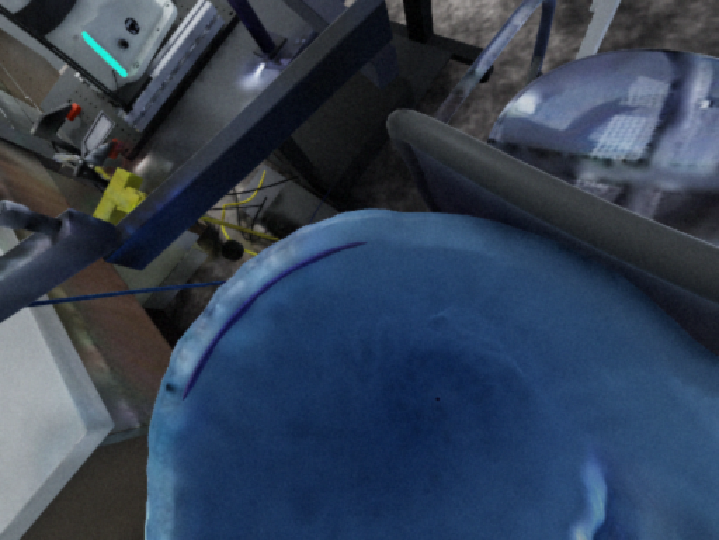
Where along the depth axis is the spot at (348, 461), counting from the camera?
approx. 60.6 cm
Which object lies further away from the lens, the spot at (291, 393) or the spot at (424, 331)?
the spot at (424, 331)
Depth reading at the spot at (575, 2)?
approx. 119.5 cm
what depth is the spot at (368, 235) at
approx. 30.6 cm
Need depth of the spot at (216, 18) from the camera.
approx. 59.4 cm
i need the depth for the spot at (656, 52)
approx. 57.7 cm
